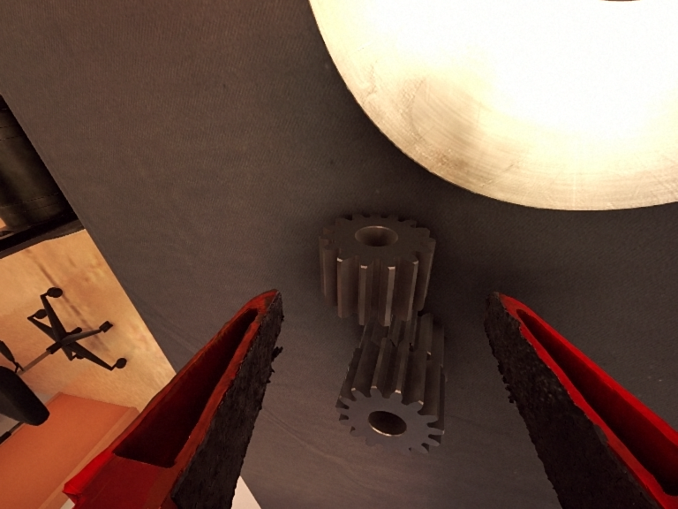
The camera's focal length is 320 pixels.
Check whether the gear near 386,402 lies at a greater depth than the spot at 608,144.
Yes.
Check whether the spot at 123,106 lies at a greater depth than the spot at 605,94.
Yes.
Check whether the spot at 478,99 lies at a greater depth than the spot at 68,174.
No.
